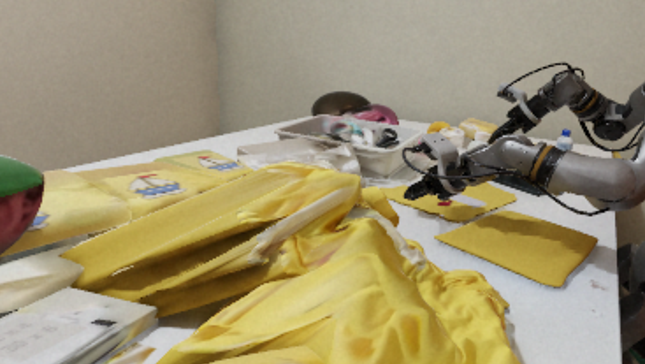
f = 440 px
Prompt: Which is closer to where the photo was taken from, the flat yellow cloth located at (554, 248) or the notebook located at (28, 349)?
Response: the notebook

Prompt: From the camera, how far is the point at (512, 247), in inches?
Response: 27.3 inches

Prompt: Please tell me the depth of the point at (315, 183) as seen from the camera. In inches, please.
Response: 21.2 inches

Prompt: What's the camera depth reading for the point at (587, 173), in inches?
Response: 23.5 inches

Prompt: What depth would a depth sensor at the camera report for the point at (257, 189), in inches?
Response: 21.7 inches

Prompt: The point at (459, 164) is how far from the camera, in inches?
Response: 28.7 inches

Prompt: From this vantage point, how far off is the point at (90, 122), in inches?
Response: 74.7 inches

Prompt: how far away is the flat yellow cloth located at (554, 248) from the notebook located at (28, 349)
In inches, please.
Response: 27.6 inches

